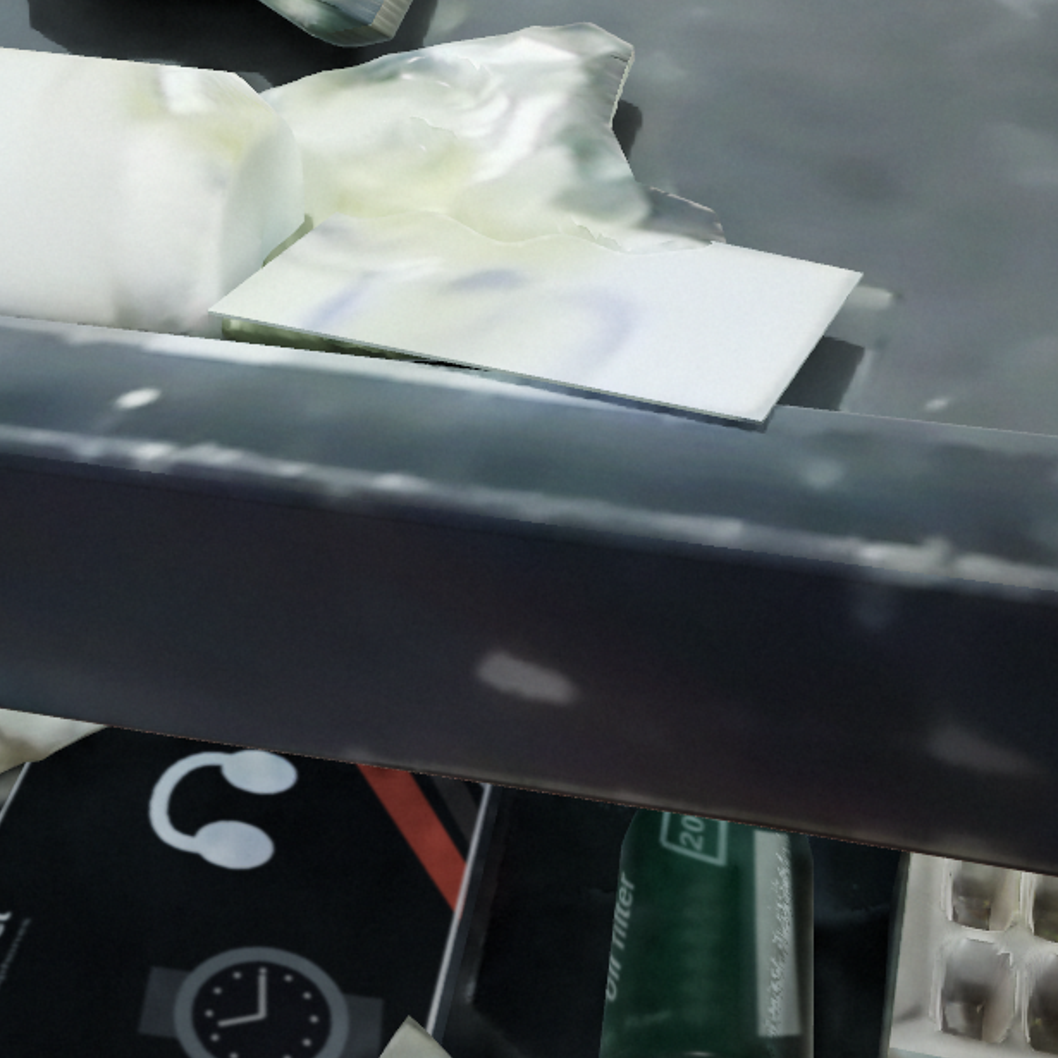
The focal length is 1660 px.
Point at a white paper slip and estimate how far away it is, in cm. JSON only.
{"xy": [489, 315], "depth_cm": 21.9}
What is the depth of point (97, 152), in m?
0.22
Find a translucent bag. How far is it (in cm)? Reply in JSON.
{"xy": [530, 157], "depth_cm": 25.7}
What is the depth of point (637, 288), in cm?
22.8
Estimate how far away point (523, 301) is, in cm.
22.3
